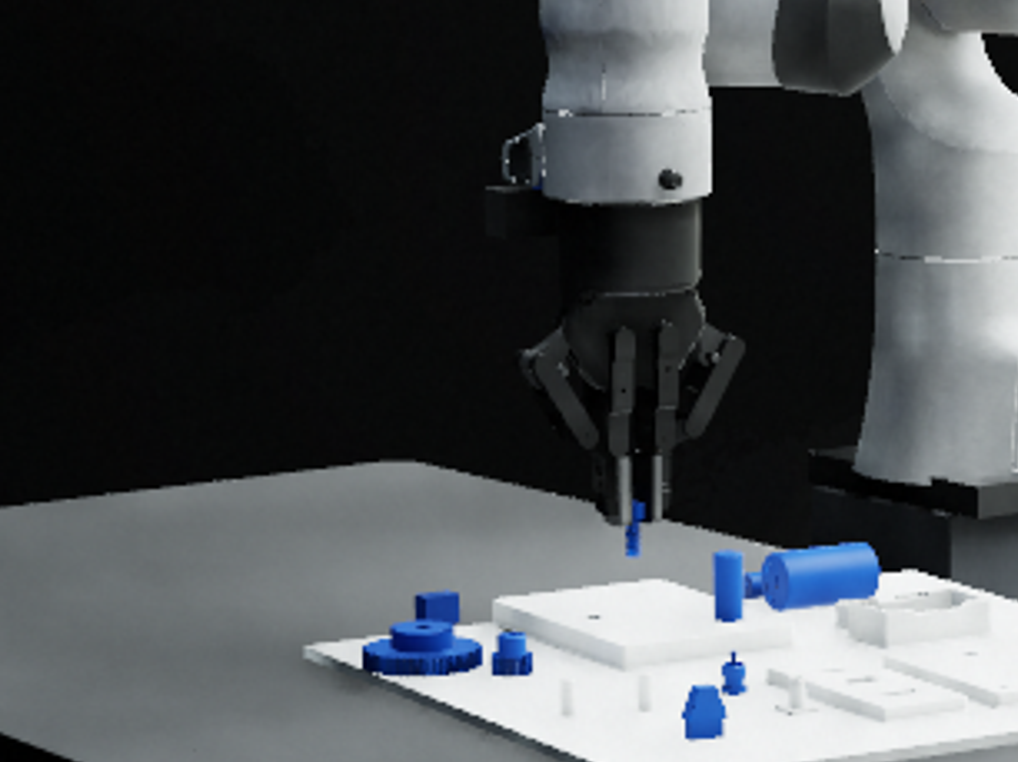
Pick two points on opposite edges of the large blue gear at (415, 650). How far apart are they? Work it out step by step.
Actual size ≈ 6.2 cm
Opposite edges: (362, 650), (481, 650)
Apparent size = 481 - 362 = 119 px
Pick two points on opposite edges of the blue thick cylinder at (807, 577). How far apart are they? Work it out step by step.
Actual size ≈ 6.5 cm
Opposite edges: (762, 583), (878, 570)
Apparent size = sqrt((878 - 762)^2 + (583 - 570)^2) = 117 px
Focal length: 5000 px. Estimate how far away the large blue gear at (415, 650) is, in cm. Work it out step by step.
Distance = focal length * actual size / apparent size = 5000 * 6.2 / 119 = 260.5 cm
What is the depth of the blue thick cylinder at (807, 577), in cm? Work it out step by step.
Distance = focal length * actual size / apparent size = 5000 * 6.5 / 117 = 277.8 cm
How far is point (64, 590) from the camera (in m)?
2.87
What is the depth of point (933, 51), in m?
3.13
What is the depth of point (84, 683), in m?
2.62
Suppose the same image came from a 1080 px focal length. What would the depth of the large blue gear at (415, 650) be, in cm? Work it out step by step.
Distance = focal length * actual size / apparent size = 1080 * 6.2 / 119 = 56.3 cm
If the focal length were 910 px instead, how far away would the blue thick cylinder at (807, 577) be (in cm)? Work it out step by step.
Distance = focal length * actual size / apparent size = 910 * 6.5 / 117 = 50.6 cm
